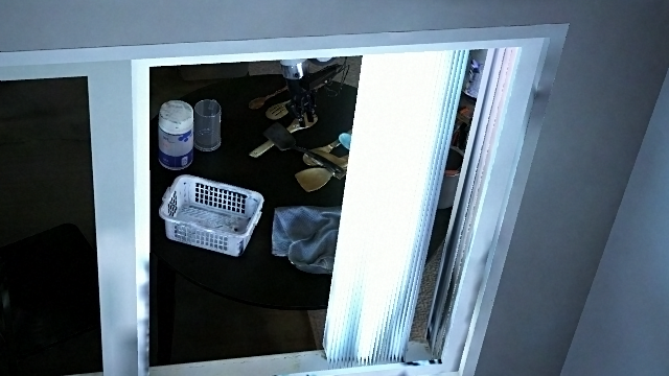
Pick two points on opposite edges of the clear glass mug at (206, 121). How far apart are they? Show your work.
Actual size ≈ 17.0 cm
Opposite edges: (206, 99), (206, 151)
Apparent size = 151 − 99 = 52 px
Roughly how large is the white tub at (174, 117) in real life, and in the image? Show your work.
Actual size ≈ 23.1 cm
Opposite edges: (176, 100), (176, 170)
Apparent size = 170 − 100 = 70 px
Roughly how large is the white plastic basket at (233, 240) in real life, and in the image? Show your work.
Actual size ≈ 28.9 cm
Opposite edges: (163, 202), (254, 226)
Apparent size = √((254 − 163)² + (226 − 202)²) = 94 px
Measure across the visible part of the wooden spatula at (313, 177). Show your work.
Actual size ≈ 11.3 cm
Opposite edges: (300, 184), (330, 169)
Apparent size = √((330 − 300)² + (184 − 169)²) = 34 px
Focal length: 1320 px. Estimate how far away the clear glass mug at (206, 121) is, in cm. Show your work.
Distance = focal length × actual size ÷ apparent size = 1320 × 17.0 ÷ 52 = 431.5 cm
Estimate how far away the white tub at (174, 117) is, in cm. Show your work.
Distance = focal length × actual size ÷ apparent size = 1320 × 23.1 ÷ 70 = 435.6 cm
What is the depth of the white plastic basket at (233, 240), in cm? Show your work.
Distance = focal length × actual size ÷ apparent size = 1320 × 28.9 ÷ 94 = 405.8 cm
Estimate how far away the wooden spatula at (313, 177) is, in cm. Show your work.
Distance = focal length × actual size ÷ apparent size = 1320 × 11.3 ÷ 34 = 438.7 cm
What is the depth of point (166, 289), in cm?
416.0
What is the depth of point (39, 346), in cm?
407.6
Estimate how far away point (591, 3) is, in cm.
269.5
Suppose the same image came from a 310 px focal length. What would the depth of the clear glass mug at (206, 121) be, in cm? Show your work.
Distance = focal length × actual size ÷ apparent size = 310 × 17.0 ÷ 52 = 101.3 cm
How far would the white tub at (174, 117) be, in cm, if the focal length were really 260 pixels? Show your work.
Distance = focal length × actual size ÷ apparent size = 260 × 23.1 ÷ 70 = 85.8 cm
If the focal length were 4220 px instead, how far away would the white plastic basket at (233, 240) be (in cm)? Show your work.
Distance = focal length × actual size ÷ apparent size = 4220 × 28.9 ÷ 94 = 1297.4 cm
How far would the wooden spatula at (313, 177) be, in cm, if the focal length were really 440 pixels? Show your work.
Distance = focal length × actual size ÷ apparent size = 440 × 11.3 ÷ 34 = 146.2 cm
